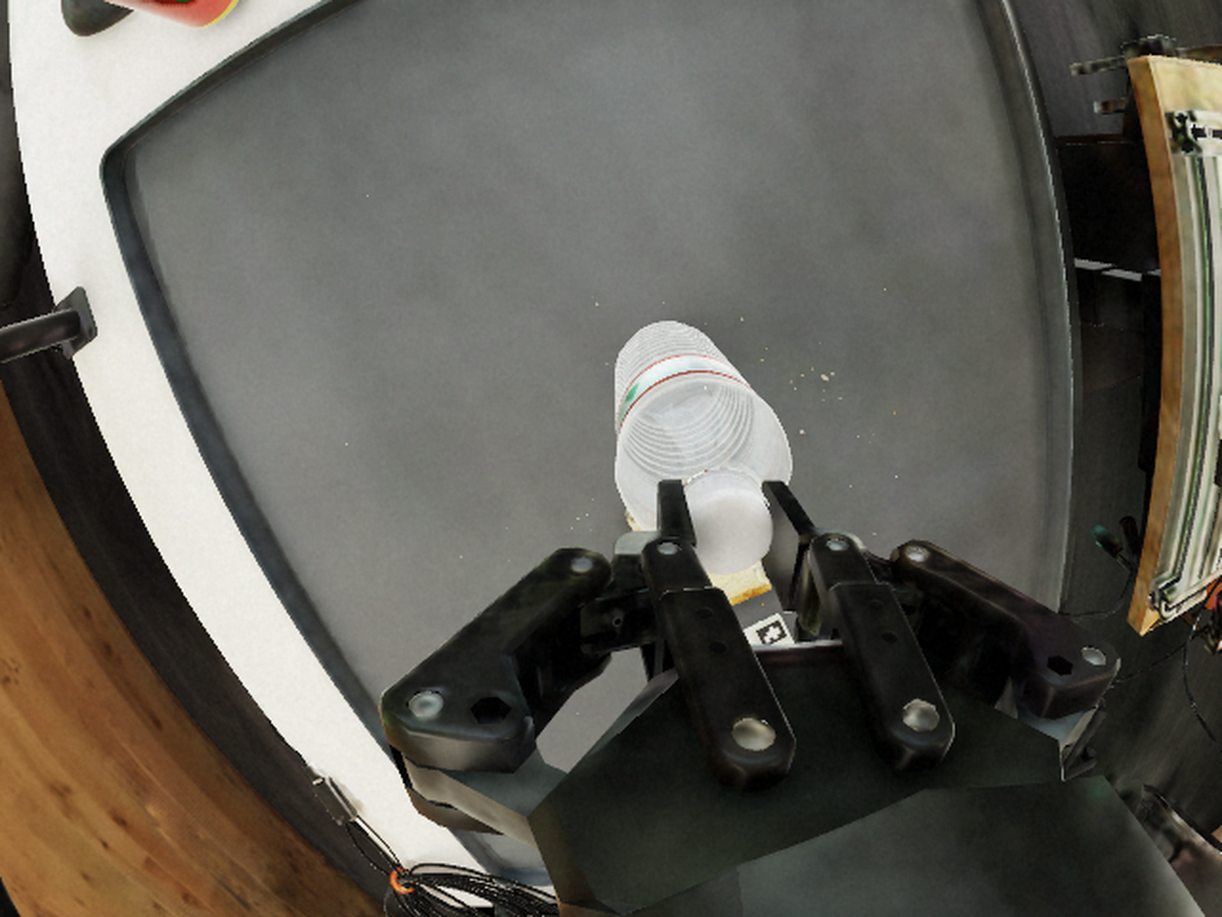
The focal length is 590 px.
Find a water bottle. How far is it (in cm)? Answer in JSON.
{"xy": [711, 404], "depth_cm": 17.9}
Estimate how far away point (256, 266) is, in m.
0.323
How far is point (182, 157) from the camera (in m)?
0.291
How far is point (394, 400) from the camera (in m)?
0.358
